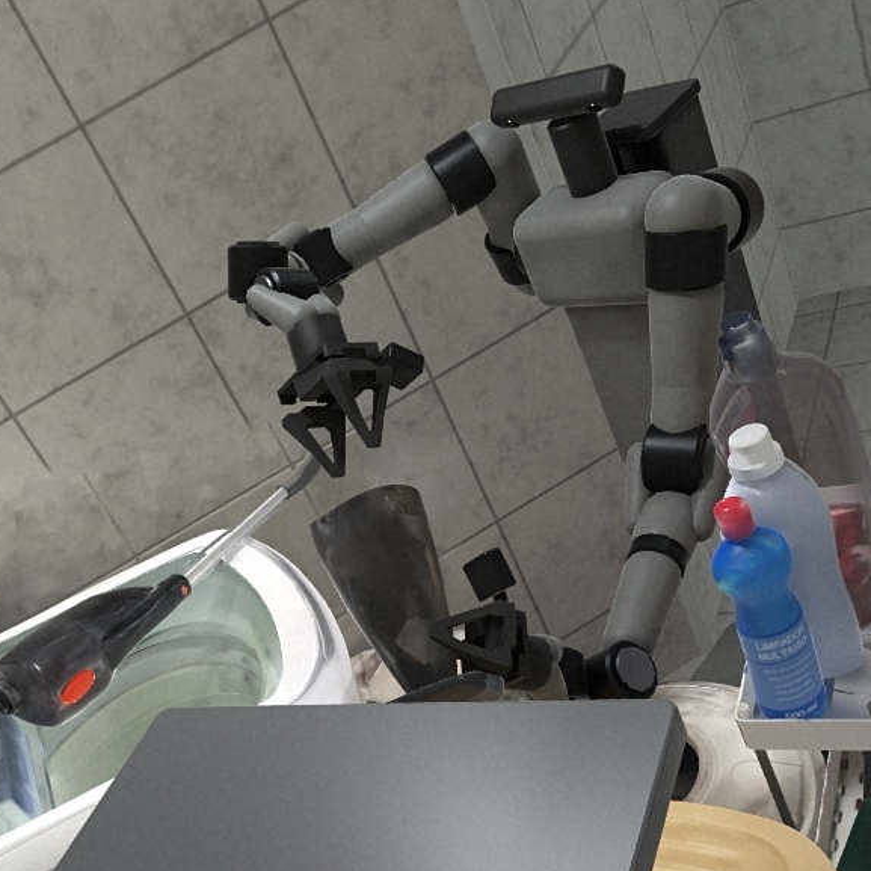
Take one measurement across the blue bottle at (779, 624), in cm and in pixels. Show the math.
Real span ≈ 5.8 cm
Edge pixels: (738, 635), (805, 618)
Span in pixels = √((805 − 738)² + (635 − 618)²) = 69 px
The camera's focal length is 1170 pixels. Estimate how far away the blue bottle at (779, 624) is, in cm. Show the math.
Depth = focal length × real span ÷ span in pixels = 1170 × 5.8 ÷ 69 = 98.3 cm
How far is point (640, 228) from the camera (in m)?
1.349
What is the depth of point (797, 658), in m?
1.030
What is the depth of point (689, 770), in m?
1.752
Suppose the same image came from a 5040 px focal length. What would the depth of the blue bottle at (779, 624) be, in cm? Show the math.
Depth = focal length × real span ÷ span in pixels = 5040 × 5.8 ÷ 69 = 423.7 cm
